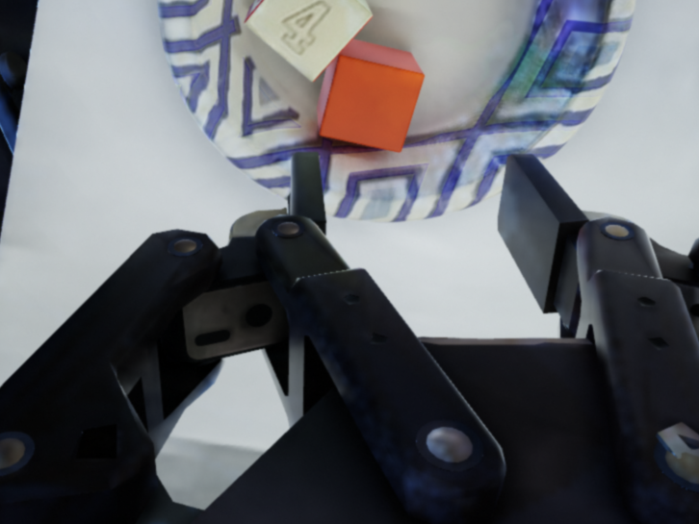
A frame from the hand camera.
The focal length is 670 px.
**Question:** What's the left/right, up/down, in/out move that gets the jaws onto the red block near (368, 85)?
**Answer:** Left by 0.2 inches, up by 0.3 inches, forward by 2.5 inches.

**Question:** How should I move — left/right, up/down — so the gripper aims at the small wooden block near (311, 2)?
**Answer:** Left by 0.9 inches, up by 1.3 inches.

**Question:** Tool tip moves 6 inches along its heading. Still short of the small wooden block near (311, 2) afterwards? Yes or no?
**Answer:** No.

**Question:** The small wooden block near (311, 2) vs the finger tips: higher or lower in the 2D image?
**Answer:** Higher.

